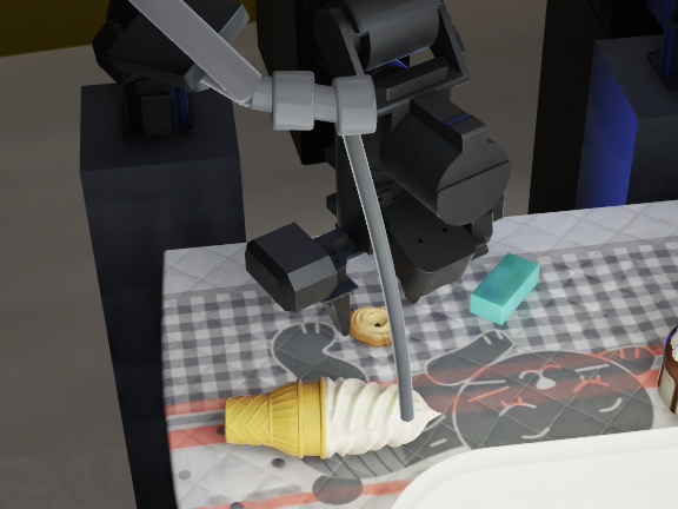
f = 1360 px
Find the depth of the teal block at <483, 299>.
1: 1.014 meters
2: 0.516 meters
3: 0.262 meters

1

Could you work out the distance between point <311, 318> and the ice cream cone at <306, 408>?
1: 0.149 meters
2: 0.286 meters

1

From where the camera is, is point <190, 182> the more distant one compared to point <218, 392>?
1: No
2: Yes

2

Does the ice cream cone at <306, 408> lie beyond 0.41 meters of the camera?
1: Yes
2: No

1

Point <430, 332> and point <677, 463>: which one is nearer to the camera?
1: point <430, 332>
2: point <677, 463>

2

